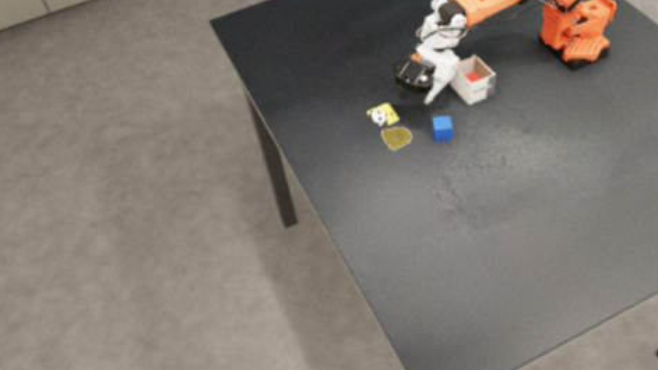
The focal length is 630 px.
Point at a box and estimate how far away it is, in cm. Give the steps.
Pixel: (460, 84)
Edge pixels: (459, 94), (487, 66)
Span in the image = √((487 − 459)² + (94 − 66)²) = 40 px
True span ≈ 6.9 cm
Distance from the camera = focal length × true span ÷ span in the image = 630 × 6.9 ÷ 40 = 108.7 cm
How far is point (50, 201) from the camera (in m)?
2.002
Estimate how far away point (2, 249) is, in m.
1.902
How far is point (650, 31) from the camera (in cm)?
118.2
